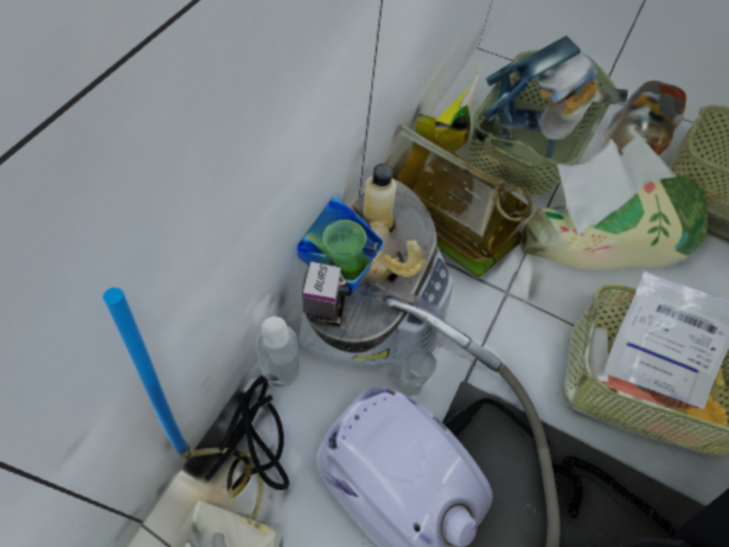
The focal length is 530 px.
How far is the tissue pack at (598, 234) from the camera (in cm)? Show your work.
True span: about 21.7 cm
Opposite edges: (522, 250), (707, 213)
Span in pixels = sqrt((707 - 522)^2 + (250 - 213)^2) = 189 px
Distance = focal length * true span / span in pixels = 530 * 21.7 / 189 = 60.9 cm
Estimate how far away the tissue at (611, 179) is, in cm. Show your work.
True span: about 6.4 cm
Opposite edges: (596, 153), (625, 202)
Span in pixels = sqrt((625 - 596)^2 + (202 - 153)^2) = 57 px
Distance = focal length * true span / span in pixels = 530 * 6.4 / 57 = 59.5 cm
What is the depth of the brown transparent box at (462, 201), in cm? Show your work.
True span: about 9.0 cm
Opposite edges: (418, 176), (489, 217)
Span in pixels = sqrt((489 - 418)^2 + (217 - 176)^2) = 82 px
Distance = focal length * true span / span in pixels = 530 * 9.0 / 82 = 58.2 cm
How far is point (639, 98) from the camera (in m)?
0.66
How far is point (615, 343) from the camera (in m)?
0.52
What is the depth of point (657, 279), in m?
0.51
